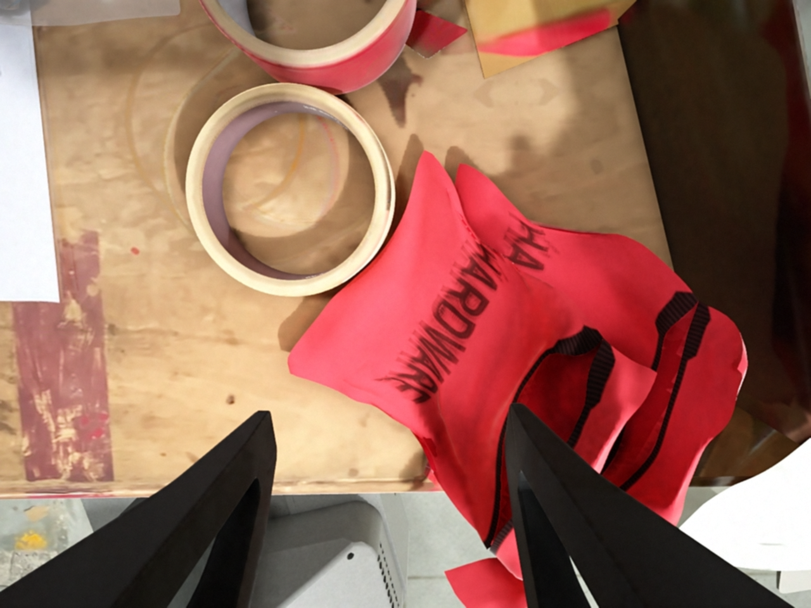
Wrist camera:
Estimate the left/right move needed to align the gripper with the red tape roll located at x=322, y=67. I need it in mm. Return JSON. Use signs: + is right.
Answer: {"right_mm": -29}
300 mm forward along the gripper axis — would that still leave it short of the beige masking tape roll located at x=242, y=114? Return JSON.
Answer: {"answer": false}
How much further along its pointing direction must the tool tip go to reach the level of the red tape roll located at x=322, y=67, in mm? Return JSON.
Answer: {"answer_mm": 133}
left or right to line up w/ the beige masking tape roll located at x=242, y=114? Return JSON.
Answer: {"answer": "left"}
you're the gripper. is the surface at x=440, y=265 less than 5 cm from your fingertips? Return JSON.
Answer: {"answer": false}
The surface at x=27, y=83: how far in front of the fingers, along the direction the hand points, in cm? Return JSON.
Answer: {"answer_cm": 18.5}
